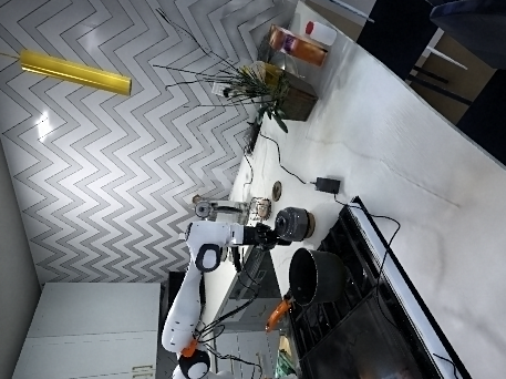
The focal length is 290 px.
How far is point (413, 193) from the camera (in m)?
0.703
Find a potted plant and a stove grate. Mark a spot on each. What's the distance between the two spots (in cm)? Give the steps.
Potted plant: at (292, 91), depth ≈ 110.6 cm
Stove grate: at (337, 243), depth ≈ 90.6 cm
Gap in the image plane ≈ 57.6 cm
Depth gap = 110.6 - 90.6 = 20.0 cm
Straight-line distance = sqrt(gap in the image plane^2 + depth gap^2) = sqrt(57.6^2 + 20.0^2) = 61.0 cm
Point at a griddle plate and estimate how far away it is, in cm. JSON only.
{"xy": [343, 368], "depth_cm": 82.6}
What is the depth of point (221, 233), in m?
0.997
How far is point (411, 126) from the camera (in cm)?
73.0
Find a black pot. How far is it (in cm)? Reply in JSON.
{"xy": [311, 283], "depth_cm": 95.1}
